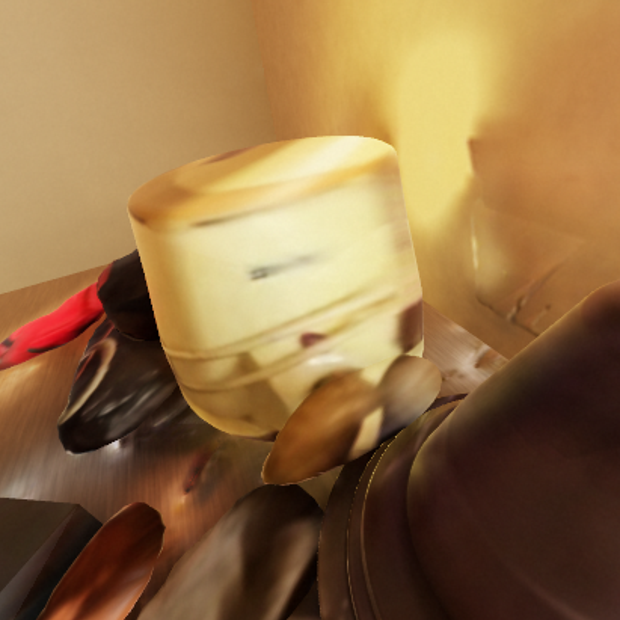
Question: camera distance: the spot at (444, 616) less than the cream rounded cylinder seen at (305, 356)?
A. No B. Yes
Answer: B. Yes

Question: Determine whether the spot at (38, 85) is positioned at a distance of less than 2.3 m from the camera.
A. No B. Yes
Answer: B. Yes

Question: depth from camera for the spot at (388, 242)
A. 0.205 m B. 0.431 m C. 0.097 m
Answer: A. 0.205 m

Question: Would you say the spot at (313, 405) sits under 0.1 m away from the camera?
A. No B. Yes
Answer: A. No

Question: distance from camera to the spot at (124, 537)?
A. 0.099 m B. 0.148 m C. 0.220 m
Answer: B. 0.148 m

Question: Depth estimate for the spot at (79, 519), please.
A. 0.281 m B. 0.162 m
Answer: B. 0.162 m

